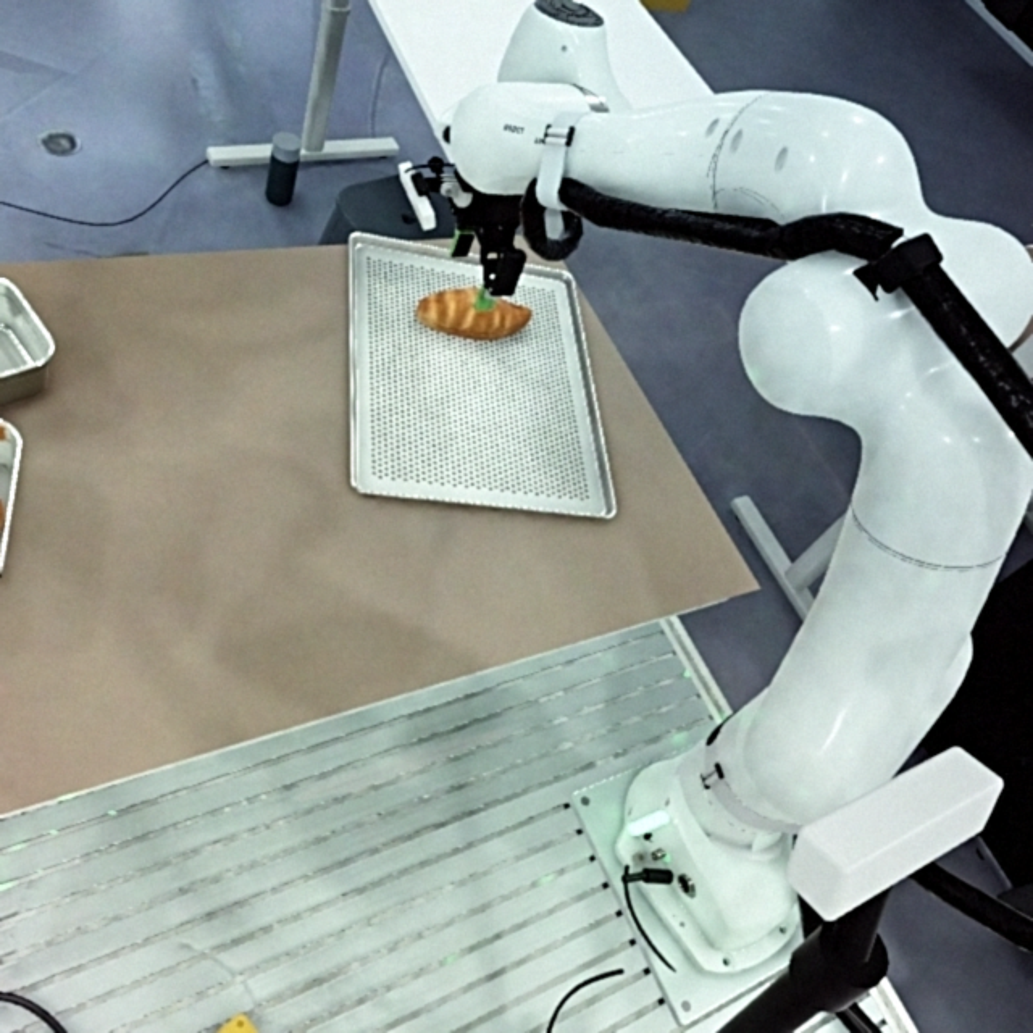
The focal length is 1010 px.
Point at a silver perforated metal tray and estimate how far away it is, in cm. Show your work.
Position in the image: (360, 291)
Edge pixels: (350, 375), (592, 375)
Size in the image = 592 − 350 = 242 px
Actual size ≈ 31.1 cm
Depth = focal length × actual size / size in the image = 1010 × 31.1 / 242 = 129.8 cm
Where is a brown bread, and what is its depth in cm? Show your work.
Position in the image: (439, 307)
Edge pixels: (416, 313), (532, 313)
Size in the image = 532 − 416 = 116 px
Actual size ≈ 15.1 cm
Depth = focal length × actual size / size in the image = 1010 × 15.1 / 116 = 131.5 cm
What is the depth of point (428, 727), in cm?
108.2
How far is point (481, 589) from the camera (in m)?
1.055
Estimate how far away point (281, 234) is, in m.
2.543
